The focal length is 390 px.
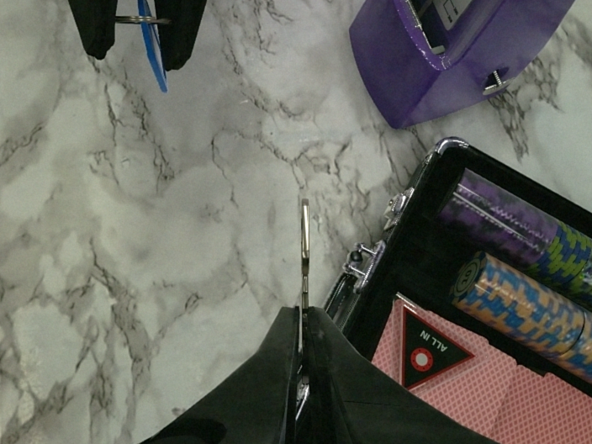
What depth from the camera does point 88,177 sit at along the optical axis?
27.4cm

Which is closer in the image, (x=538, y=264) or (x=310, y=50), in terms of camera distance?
(x=538, y=264)

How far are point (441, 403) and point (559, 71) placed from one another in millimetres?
276

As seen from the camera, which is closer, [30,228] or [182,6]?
[182,6]

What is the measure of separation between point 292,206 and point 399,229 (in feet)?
0.257

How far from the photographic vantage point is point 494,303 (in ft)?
0.758

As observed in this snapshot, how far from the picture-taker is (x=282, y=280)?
270 mm

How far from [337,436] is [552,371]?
251 millimetres

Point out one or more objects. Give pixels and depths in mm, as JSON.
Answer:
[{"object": "purple metronome", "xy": [405, 92], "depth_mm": 264}, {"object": "silver key", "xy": [303, 212], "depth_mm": 108}]

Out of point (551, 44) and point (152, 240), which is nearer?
point (152, 240)

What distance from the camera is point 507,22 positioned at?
214 millimetres

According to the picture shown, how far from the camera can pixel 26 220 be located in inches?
10.44

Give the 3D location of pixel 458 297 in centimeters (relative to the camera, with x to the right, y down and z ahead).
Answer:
(10.1, 4.7, 24.5)

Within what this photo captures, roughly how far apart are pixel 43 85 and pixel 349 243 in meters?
0.245

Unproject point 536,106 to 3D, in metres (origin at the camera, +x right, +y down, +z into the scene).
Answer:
(0.189, -0.091, 0.311)

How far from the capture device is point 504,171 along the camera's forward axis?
10.07 inches

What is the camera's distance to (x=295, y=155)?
28.8 cm

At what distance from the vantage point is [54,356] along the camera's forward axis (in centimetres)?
25.0
